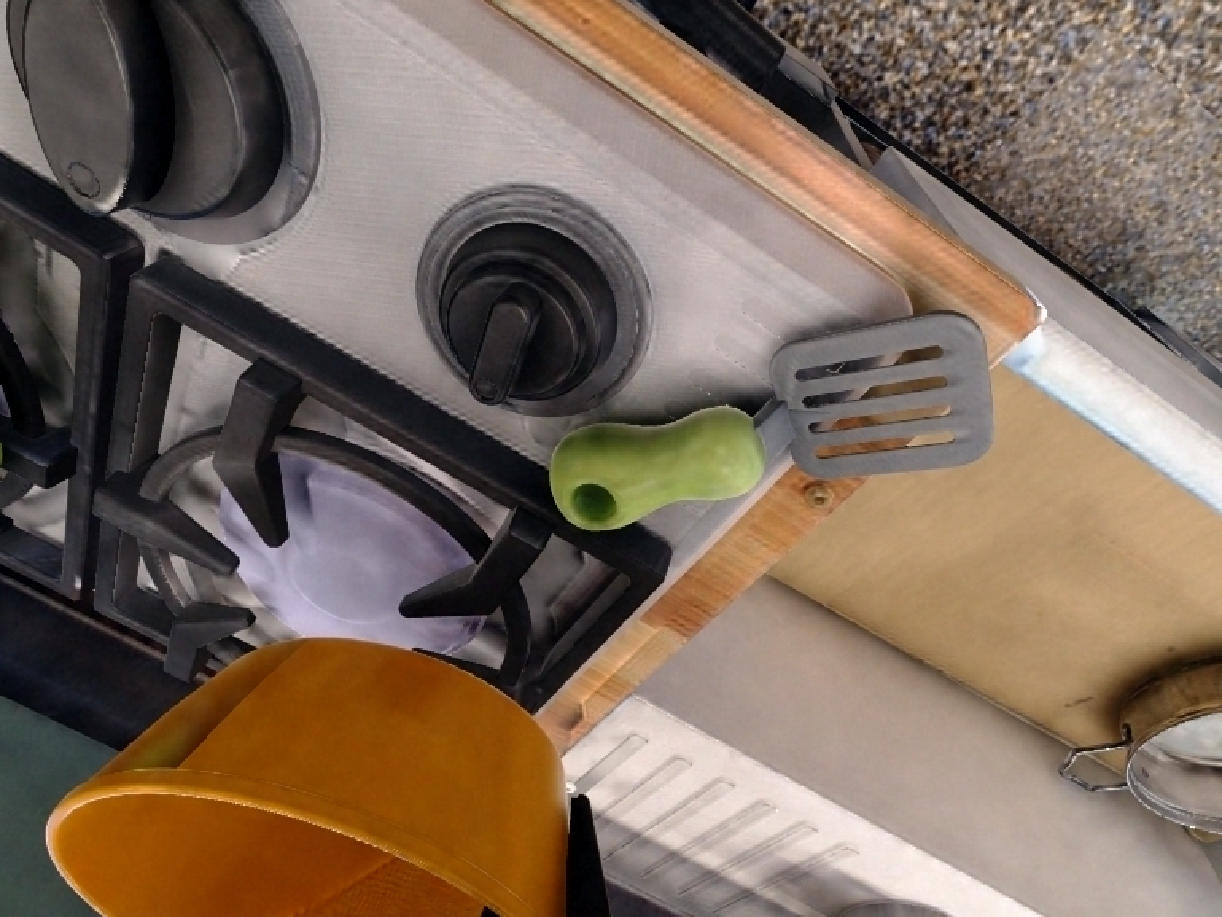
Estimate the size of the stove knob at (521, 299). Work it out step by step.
Real span ≈ 3.5 cm
Opposite edges: (486, 227), (566, 392)
Span in pixels = sqrt((566 - 486)^2 + (392 - 227)^2) = 183 px
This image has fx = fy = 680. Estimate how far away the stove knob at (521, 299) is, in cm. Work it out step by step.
Distance from the camera = focal length * real span / span in pixels = 680 * 3.5 / 183 = 13.0 cm
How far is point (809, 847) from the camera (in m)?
0.255
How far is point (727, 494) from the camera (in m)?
0.134
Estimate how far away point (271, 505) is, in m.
0.164
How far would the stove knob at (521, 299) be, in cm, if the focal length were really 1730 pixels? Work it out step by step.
Distance from the camera = focal length * real span / span in pixels = 1730 * 3.5 / 183 = 33.1 cm
